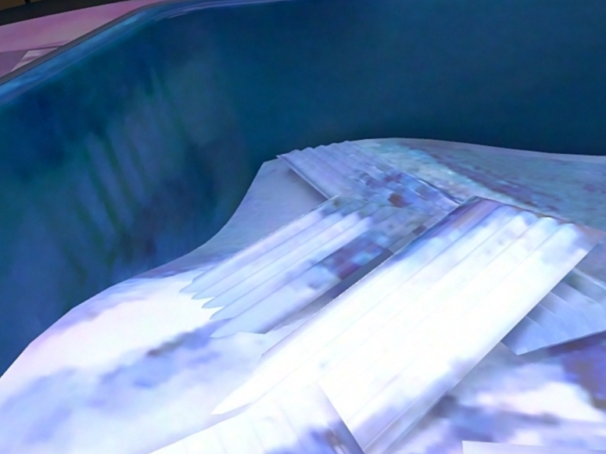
* **camera-to-packed tube bag at (440, 298) distance:** 201 millimeters
* **camera-to-pixel (19, 433) distance:** 168 millimeters
* **camera-to-pixel (45, 170) distance:** 270 millimeters
* **camera-to-pixel (600, 255) distance:** 249 millimeters
